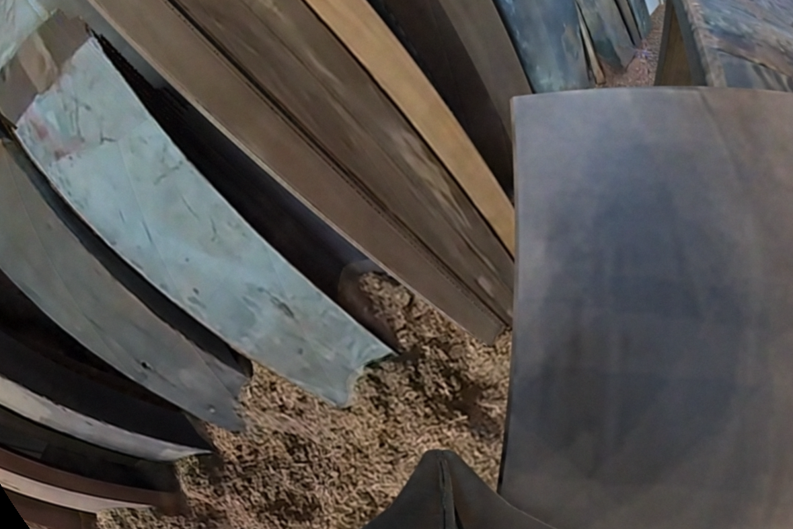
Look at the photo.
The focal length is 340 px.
Input: From fingertips to the wooden plank at pixel (297, 168), what's the distance, in metres? Reply in plain English.
Output: roughly 0.247 metres
Input: I want to know the distance between the gripper fingertips and the leaning brown plank at pixel (383, 113). In metres, please. Reply in plain English.
Output: About 0.273 metres from the leaning brown plank at pixel (383, 113).
Input: To grab the pale blue plank at pixel (140, 170), do I steer left or right? Reply in plain English.
Output: Confirmed: left.
Input: How much does the wrist need to advance for the fingertips to be even with the pale blue plank at pixel (140, 170), in metres? Reply in plain English.
Output: Still 0.184 metres.
